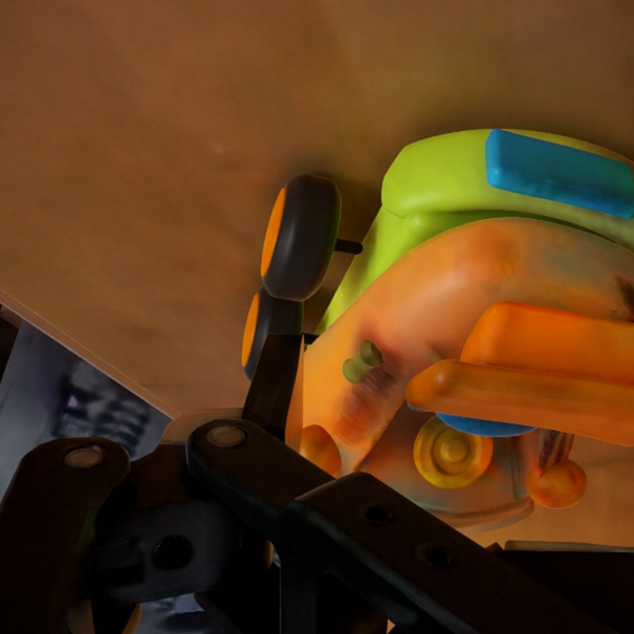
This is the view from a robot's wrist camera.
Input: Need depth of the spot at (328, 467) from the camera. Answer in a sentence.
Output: The distance between the lens and the spot at (328, 467) is 182 millimeters.
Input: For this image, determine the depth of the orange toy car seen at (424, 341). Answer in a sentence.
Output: The distance between the lens and the orange toy car seen at (424, 341) is 154 millimeters.
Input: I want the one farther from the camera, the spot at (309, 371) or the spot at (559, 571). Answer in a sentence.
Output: Of the spot at (309, 371) and the spot at (559, 571), the one with the larger depth is the spot at (309, 371).
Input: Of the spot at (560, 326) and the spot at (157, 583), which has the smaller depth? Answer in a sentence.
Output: Comparing the spot at (560, 326) and the spot at (157, 583), the smaller distance from the camera belongs to the spot at (157, 583).
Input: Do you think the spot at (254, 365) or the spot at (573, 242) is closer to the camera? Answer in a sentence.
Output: When the spot at (254, 365) and the spot at (573, 242) are compared by distance to the camera, the closer is the spot at (573, 242).
